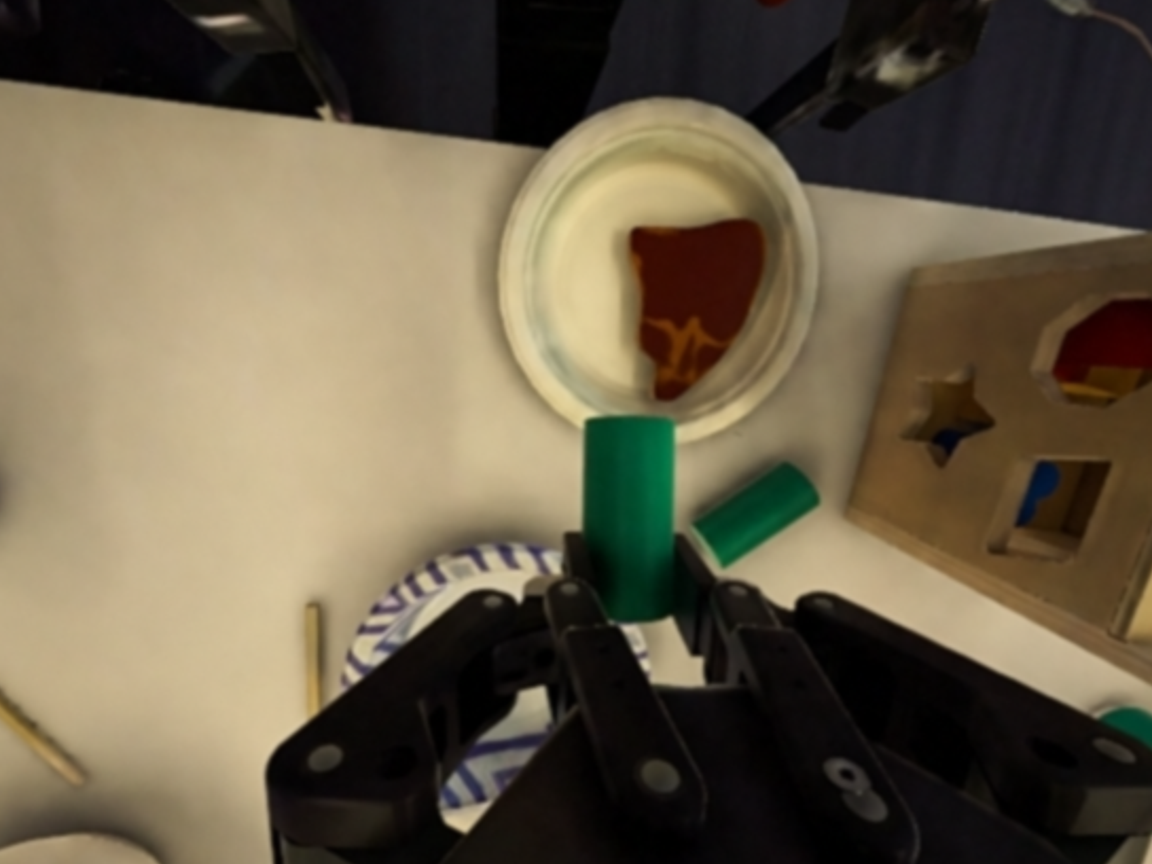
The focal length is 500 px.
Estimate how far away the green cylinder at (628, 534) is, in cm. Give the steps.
True size ≈ 6.0 cm
Edges: (628, 415), (628, 622)
Size in pixels = 622 - 415 = 207 px
Depth = focal length * true size / size in pixels = 500 * 6.0 / 207 = 14.5 cm
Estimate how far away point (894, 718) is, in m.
0.101
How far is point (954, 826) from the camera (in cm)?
6.6
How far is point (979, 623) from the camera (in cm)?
31.7
